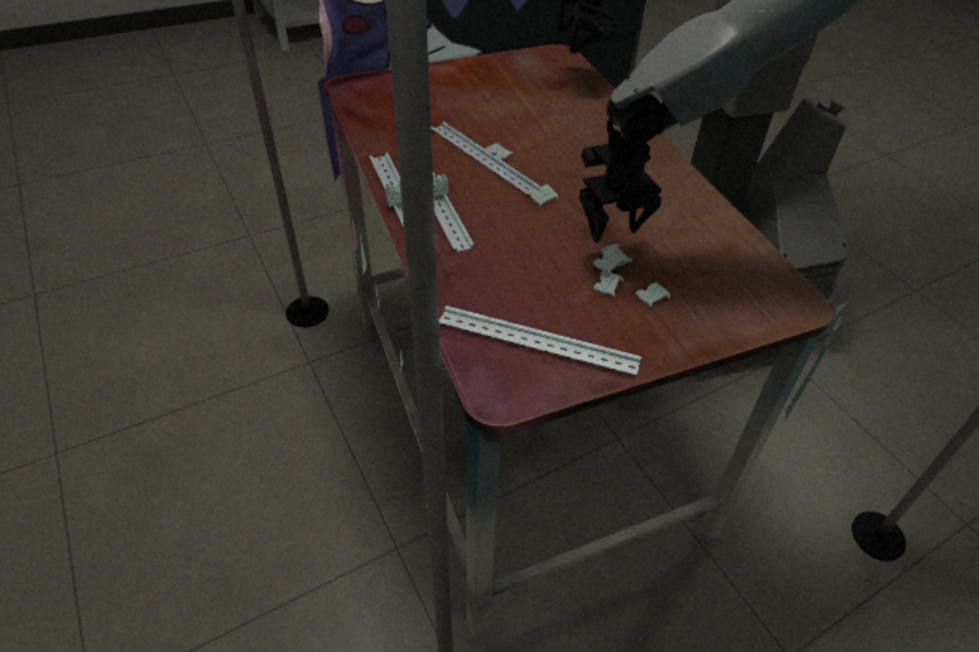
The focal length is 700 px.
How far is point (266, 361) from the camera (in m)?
1.887
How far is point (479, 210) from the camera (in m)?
1.224
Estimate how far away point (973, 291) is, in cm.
230.0
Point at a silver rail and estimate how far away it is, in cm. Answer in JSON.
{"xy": [498, 326], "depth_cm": 102.6}
